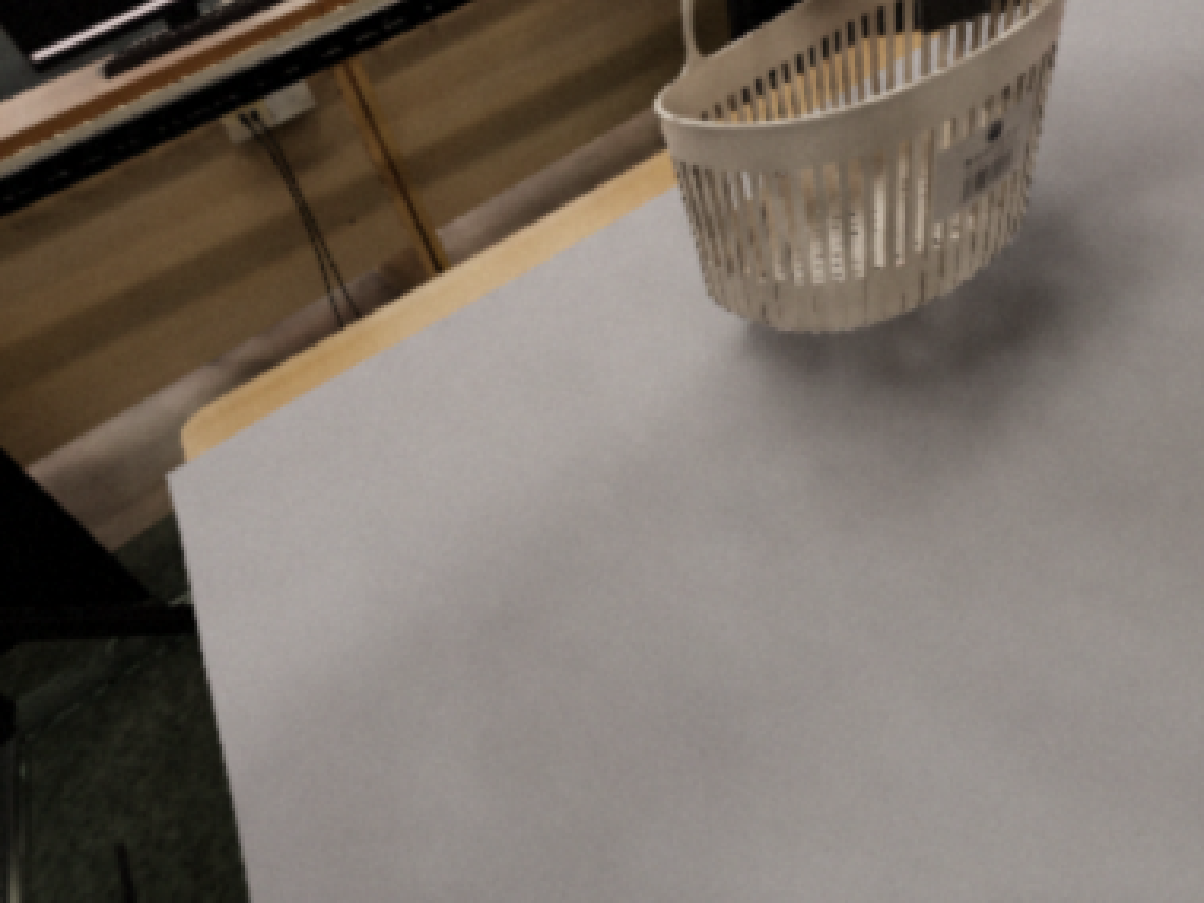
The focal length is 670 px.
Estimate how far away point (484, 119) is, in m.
1.567
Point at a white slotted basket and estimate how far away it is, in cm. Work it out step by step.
Location: (989, 166)
Edge pixels: (671, 160), (1034, 160)
Apparent size = 1034 - 671 = 363 px
Physical size ~ 14.2 cm
Depth = focal length * physical size / apparent size = 670 * 14.2 / 363 = 26.2 cm
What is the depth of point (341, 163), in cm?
143.6
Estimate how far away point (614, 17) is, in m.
1.634
